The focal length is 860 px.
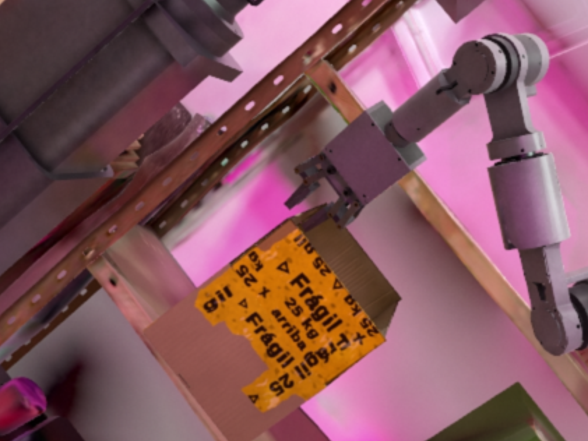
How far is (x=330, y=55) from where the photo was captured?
1449mm

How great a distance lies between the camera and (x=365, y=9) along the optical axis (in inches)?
44.79

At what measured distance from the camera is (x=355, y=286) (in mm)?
1433

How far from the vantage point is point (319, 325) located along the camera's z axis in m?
1.14

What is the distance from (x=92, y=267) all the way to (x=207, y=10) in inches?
27.20

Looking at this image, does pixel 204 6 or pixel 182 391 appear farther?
pixel 182 391

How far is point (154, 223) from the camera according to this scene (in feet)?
5.12

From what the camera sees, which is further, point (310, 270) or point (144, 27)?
point (310, 270)

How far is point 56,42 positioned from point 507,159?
0.51 meters

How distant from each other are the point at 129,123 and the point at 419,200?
0.56m

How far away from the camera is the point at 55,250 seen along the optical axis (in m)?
1.47

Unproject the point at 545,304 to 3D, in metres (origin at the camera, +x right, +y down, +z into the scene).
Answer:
(0.277, 0.093, 0.953)

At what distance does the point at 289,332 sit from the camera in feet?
3.76

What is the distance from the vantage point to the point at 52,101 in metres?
0.64

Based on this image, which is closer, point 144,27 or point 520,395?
point 144,27

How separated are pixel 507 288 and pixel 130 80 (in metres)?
0.69

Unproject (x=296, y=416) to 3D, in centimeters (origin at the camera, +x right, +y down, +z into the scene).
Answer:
(0.5, 34.4, 151.1)
